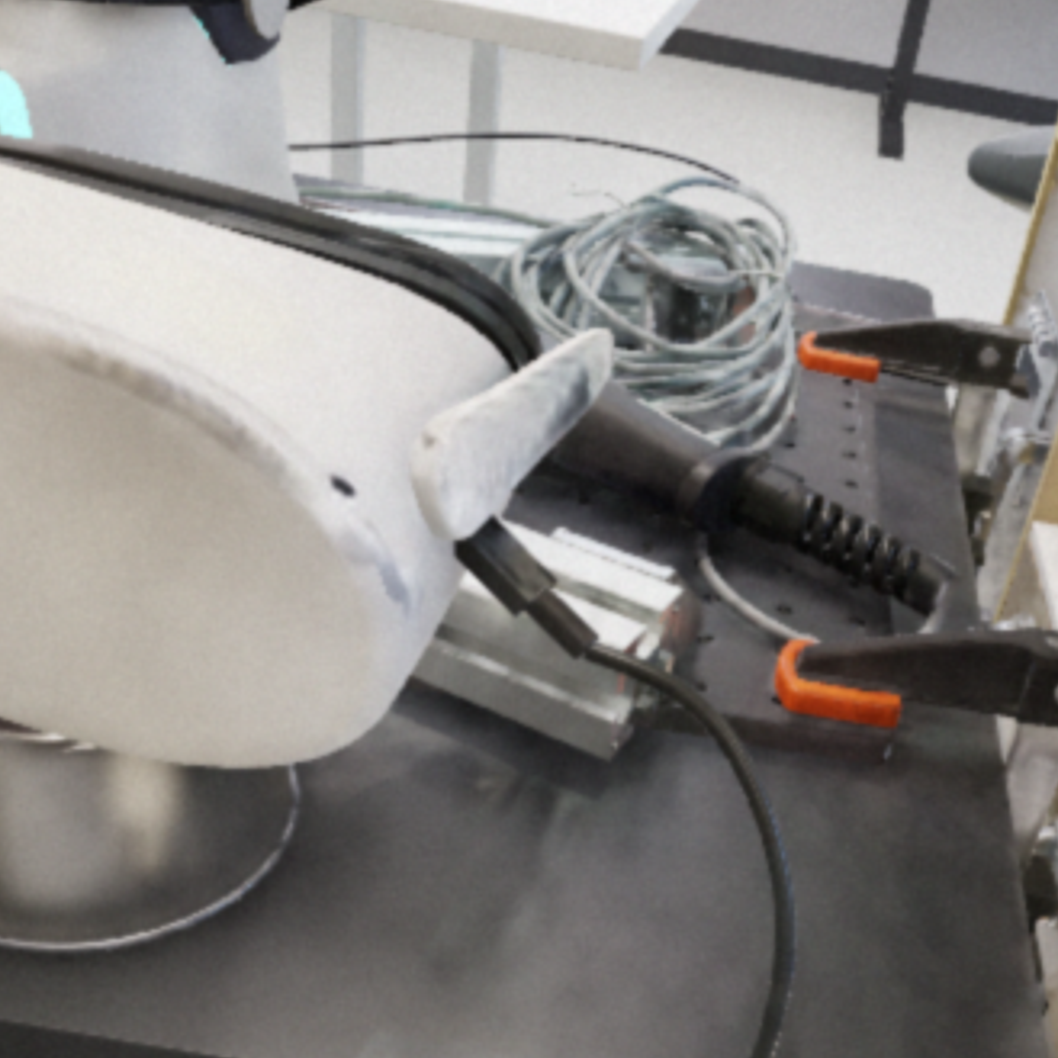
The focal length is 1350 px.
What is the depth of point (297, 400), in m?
0.236
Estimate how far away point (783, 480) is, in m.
0.469
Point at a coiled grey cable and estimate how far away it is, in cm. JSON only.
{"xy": [770, 284], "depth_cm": 59.0}
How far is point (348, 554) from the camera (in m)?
0.237
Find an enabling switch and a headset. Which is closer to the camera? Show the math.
Enabling switch: at (657, 471), depth ≈ 47.1 cm
Headset: at (229, 435), depth ≈ 22.4 cm
Depths: 22.4 < 47.1
Closer: headset
